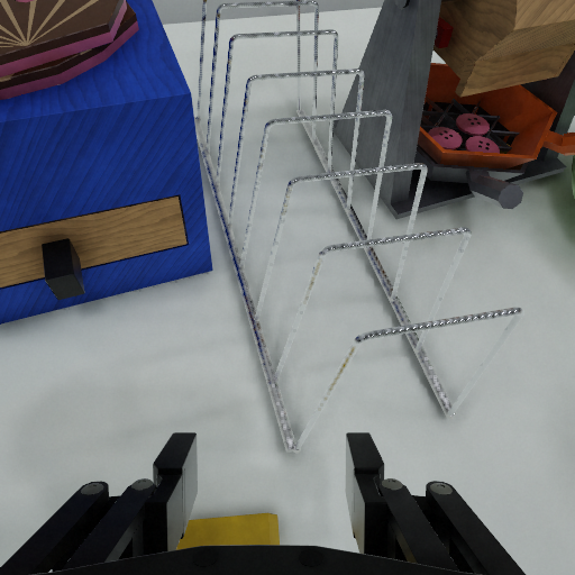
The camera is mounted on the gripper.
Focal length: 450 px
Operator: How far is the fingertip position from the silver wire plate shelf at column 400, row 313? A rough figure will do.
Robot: The straight-line distance between the gripper tips and the silver wire plate shelf at column 400, row 313 is 15 centimetres.
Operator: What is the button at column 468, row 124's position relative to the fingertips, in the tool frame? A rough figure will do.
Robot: My fingers reach the button at column 468, row 124 once I move 13 centimetres to the right, 15 centimetres up and 21 centimetres forward.
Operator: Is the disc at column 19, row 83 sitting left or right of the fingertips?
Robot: From the hand's current position, the disc at column 19, row 83 is to the left.
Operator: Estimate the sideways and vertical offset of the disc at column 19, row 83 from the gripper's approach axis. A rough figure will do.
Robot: The sideways and vertical offset from the gripper's axis to the disc at column 19, row 83 is 9 centimetres to the left and 12 centimetres up.
